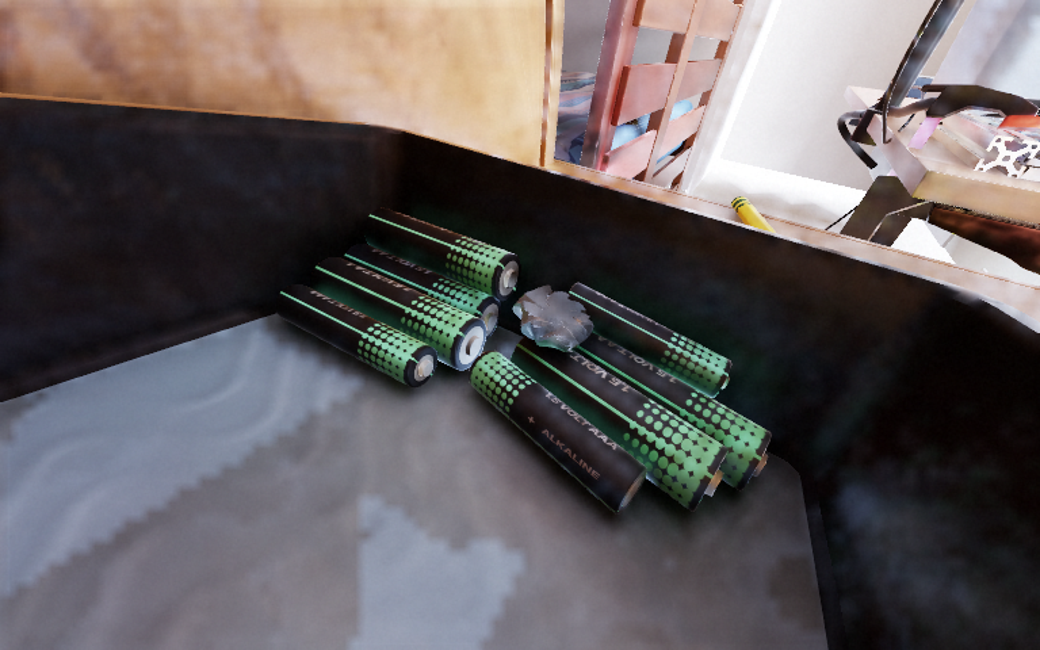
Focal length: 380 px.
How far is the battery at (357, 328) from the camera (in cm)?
9.0
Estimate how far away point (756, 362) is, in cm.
9.6
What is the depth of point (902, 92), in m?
0.724
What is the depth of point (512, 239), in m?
0.119
